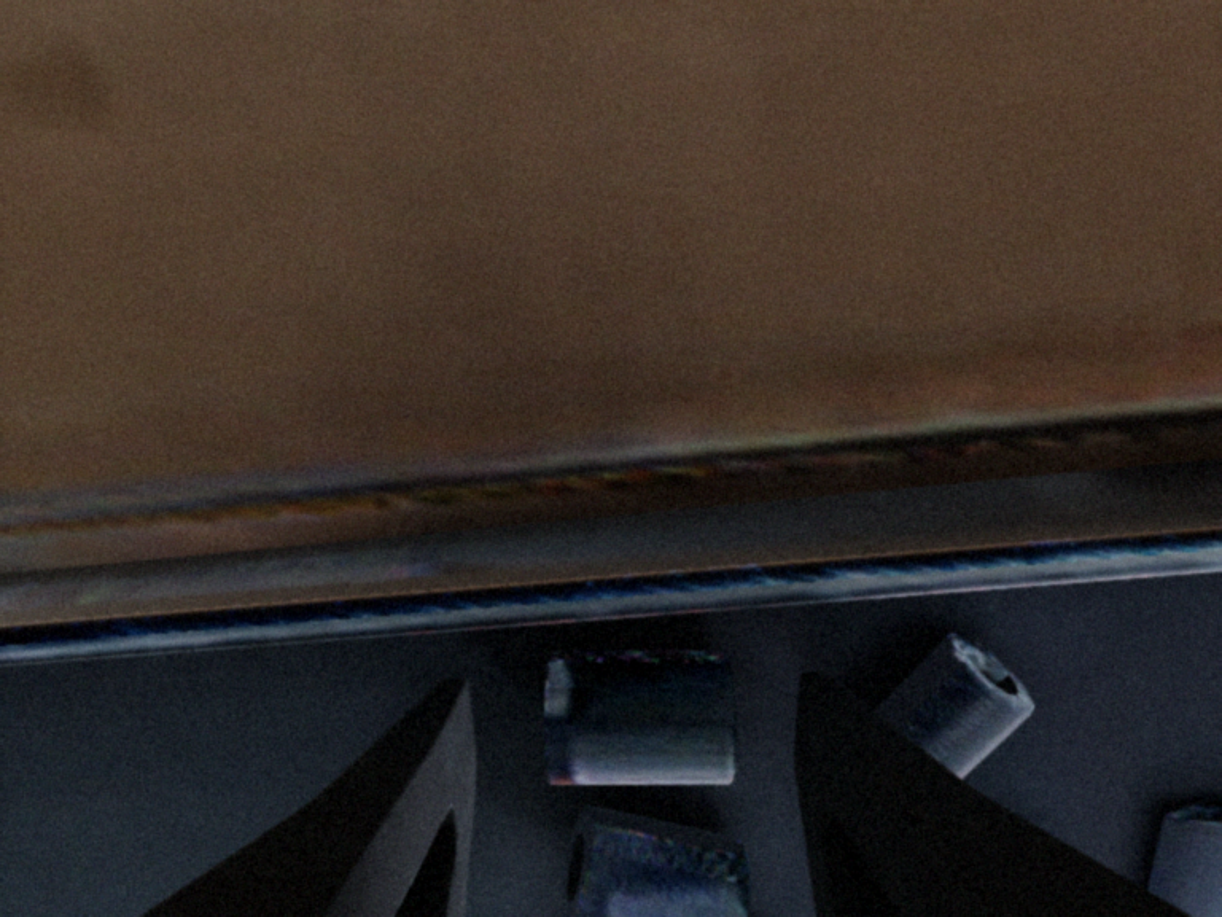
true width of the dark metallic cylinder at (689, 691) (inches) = 0.6
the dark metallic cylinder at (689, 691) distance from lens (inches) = 4.3
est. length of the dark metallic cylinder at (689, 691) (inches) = 0.9
